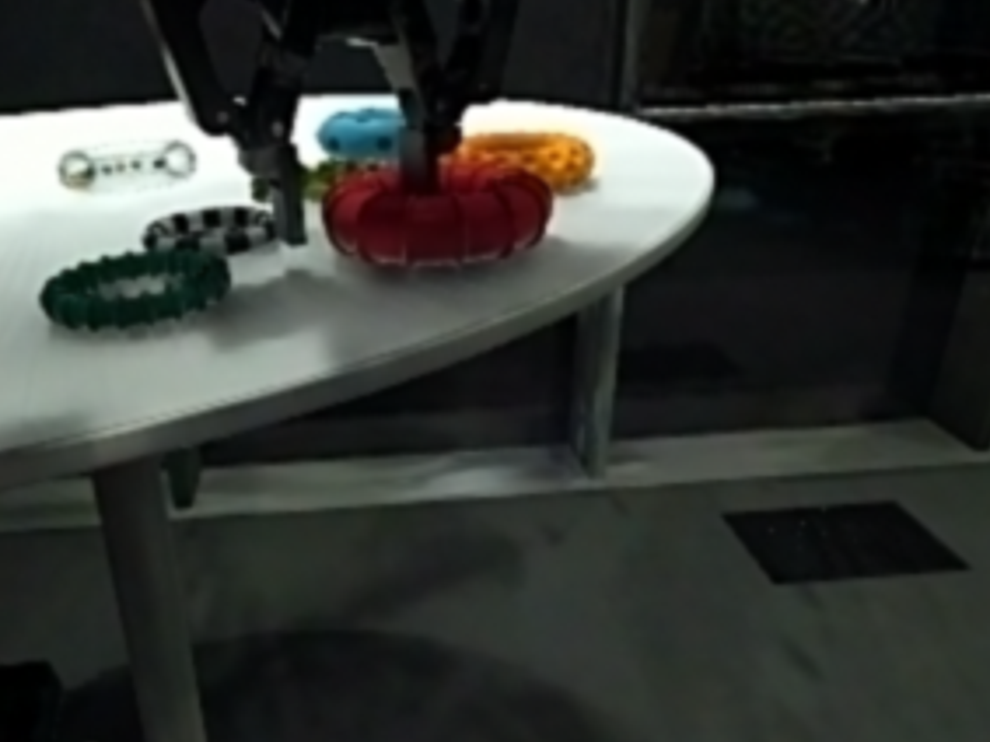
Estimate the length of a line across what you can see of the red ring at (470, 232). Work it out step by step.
Actual span ≈ 9.0 cm
Opposite edges: (322, 220), (552, 209)
Span in pixels = √((552 - 322)² + (220 - 209)²) = 230 px
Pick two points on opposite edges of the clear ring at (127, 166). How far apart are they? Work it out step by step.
Actual span ≈ 7.8 cm
Opposite edges: (59, 173), (195, 159)
Span in pixels = √((195 - 59)² + (173 - 159)²) = 137 px
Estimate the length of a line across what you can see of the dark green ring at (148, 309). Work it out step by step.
Actual span ≈ 6.1 cm
Opposite edges: (40, 304), (230, 277)
Span in pixels = √((230 - 40)² + (304 - 277)²) = 192 px
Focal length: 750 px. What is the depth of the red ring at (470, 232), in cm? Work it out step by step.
Distance from the camera = focal length × actual span / span in pixels = 750 × 9.0 / 230 = 29.3 cm
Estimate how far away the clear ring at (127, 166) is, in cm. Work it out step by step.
Distance from the camera = focal length × actual span / span in pixels = 750 × 7.8 / 137 = 42.7 cm
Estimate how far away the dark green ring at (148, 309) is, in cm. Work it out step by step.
Distance from the camera = focal length × actual span / span in pixels = 750 × 6.1 / 192 = 23.8 cm
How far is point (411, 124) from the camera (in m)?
0.298
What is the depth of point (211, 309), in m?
0.257
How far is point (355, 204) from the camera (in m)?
0.289
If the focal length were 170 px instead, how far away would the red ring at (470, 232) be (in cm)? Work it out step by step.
Distance from the camera = focal length × actual span / span in pixels = 170 × 9.0 / 230 = 6.7 cm
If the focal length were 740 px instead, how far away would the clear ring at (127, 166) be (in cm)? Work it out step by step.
Distance from the camera = focal length × actual span / span in pixels = 740 × 7.8 / 137 = 42.1 cm
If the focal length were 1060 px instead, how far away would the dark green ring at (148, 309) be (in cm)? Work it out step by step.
Distance from the camera = focal length × actual span / span in pixels = 1060 × 6.1 / 192 = 33.7 cm
